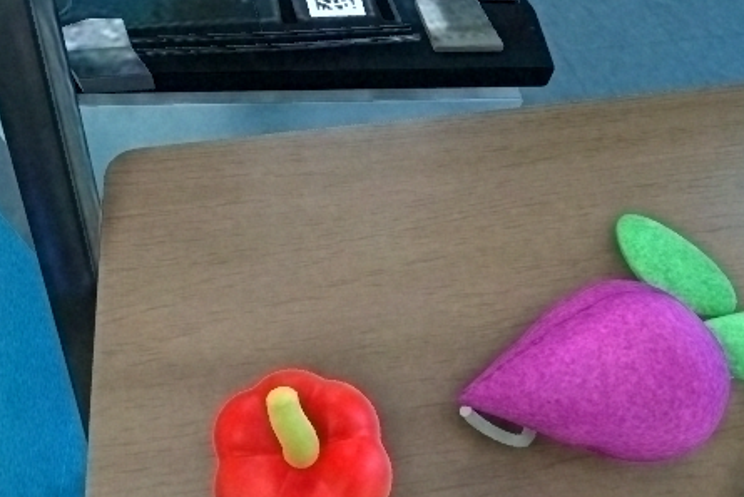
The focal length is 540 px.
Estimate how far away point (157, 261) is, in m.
0.219
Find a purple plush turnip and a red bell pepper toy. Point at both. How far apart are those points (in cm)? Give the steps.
Purple plush turnip: at (594, 372), depth ≈ 15.4 cm
Red bell pepper toy: at (301, 422), depth ≈ 11.6 cm
Difference in the image plane ≈ 8.3 cm
Depth difference = 15.4 - 11.6 = 3.8 cm
Total distance = √(difference in the image plane² + depth difference²) = √(8.3² + 3.8²) = 9.1 cm
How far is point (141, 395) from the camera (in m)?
0.190
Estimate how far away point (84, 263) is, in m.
0.212
